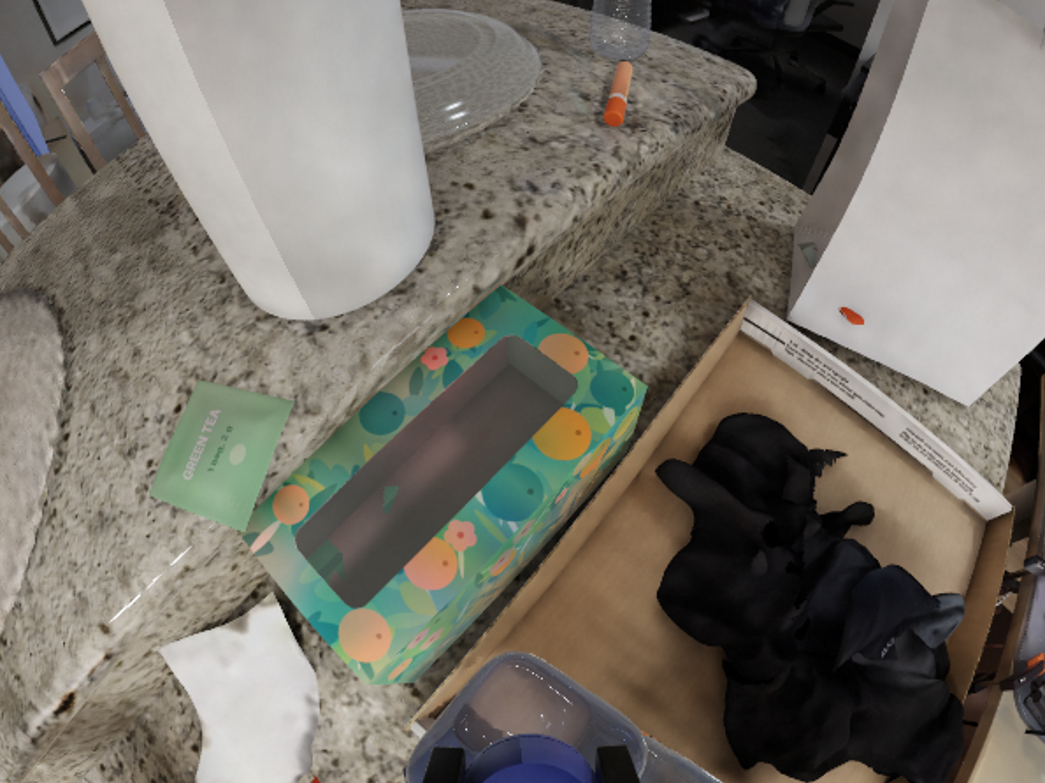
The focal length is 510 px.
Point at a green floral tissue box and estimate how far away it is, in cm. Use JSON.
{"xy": [503, 429], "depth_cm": 28.3}
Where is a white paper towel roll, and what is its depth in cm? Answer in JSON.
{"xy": [252, 93], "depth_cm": 15.1}
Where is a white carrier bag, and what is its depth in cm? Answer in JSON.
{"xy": [1031, 208], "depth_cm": 21.9}
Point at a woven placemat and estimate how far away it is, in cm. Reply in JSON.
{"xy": [7, 390], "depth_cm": 26.4}
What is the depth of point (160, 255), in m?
0.322
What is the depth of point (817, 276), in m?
0.378
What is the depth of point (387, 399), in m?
0.290
